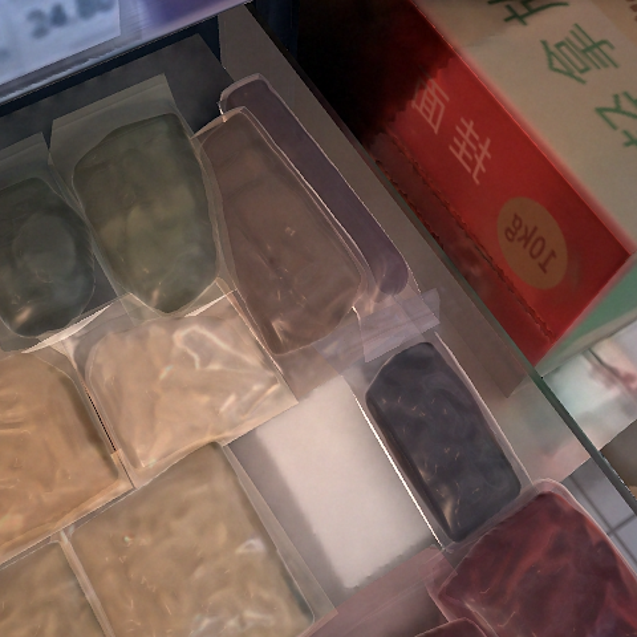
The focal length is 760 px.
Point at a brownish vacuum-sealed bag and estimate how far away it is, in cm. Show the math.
Location: (287, 291)
Edges: (227, 280), (327, 210)
Apparent span = √((327 - 227)² + (280 - 210)²) = 122 px
True span ≈ 8.2 cm
Distance = focal length × true span / apparent span = 760 × 8.2 / 122 = 51.1 cm
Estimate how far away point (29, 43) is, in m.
0.211
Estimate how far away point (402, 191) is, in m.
0.604
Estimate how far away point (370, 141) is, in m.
0.612
